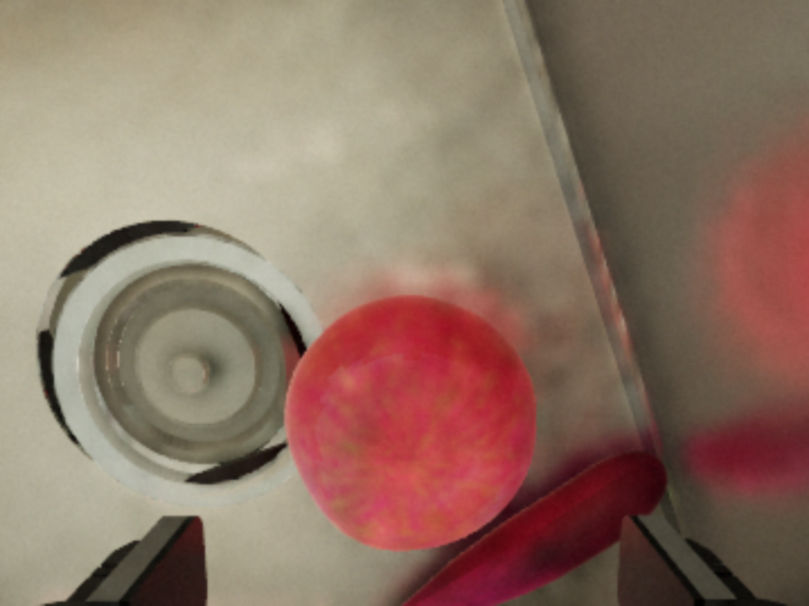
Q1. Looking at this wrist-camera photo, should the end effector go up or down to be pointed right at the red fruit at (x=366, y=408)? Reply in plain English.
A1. Should be up.

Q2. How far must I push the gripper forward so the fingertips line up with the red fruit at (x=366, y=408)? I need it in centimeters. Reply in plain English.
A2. The red fruit at (x=366, y=408) is 6.2 centimeters ahead.

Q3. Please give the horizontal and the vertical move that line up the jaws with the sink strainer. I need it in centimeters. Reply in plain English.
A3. Roughly 8.7 centimeters to the left and 1.1 centimeters up.

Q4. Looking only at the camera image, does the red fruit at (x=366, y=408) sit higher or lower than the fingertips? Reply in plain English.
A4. In the camera image, the red fruit at (x=366, y=408) appears higher than the fingertips.

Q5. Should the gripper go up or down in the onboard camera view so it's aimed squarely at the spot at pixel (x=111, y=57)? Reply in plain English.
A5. Go up.

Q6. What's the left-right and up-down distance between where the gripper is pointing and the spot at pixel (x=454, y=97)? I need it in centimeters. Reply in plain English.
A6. Correction is 1.5 centimeters to the right and 11.5 centimeters up.

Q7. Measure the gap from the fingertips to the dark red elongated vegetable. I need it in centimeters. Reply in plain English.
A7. 12.7 centimeters away.

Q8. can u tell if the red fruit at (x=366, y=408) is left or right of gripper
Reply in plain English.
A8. Left, no doubt.

